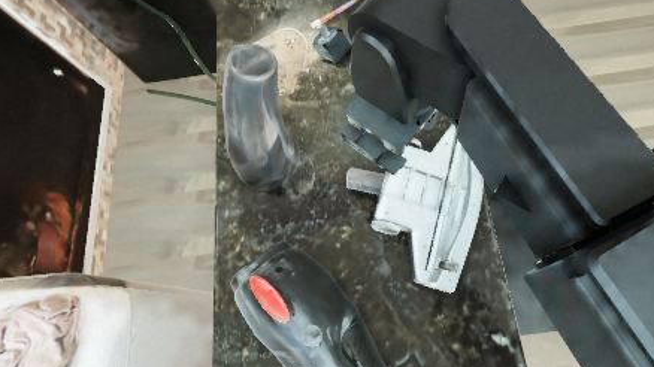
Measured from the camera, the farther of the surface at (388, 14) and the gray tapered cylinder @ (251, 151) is the gray tapered cylinder @ (251, 151).
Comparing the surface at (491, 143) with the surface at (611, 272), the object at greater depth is the surface at (491, 143).
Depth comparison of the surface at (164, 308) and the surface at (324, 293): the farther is the surface at (164, 308).
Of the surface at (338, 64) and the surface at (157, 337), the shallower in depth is the surface at (338, 64).
